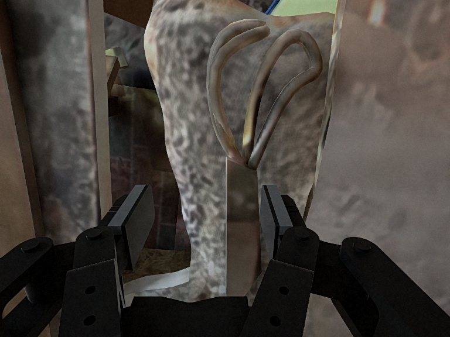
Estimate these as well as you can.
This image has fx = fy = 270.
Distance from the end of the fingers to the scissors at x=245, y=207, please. 0.072 m
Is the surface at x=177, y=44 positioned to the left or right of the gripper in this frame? left
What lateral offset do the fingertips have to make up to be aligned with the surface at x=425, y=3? right by 0.129 m
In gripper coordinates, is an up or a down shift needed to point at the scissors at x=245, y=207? down
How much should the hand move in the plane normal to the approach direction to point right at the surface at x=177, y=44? left by 0.022 m; up by 0.075 m
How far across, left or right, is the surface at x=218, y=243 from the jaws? right by 0.003 m
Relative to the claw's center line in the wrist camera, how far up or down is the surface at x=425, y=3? up by 0.097 m
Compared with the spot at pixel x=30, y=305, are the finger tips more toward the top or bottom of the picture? top
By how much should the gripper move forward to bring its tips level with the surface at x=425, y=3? 0.069 m
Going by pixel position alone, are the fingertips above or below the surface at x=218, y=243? above
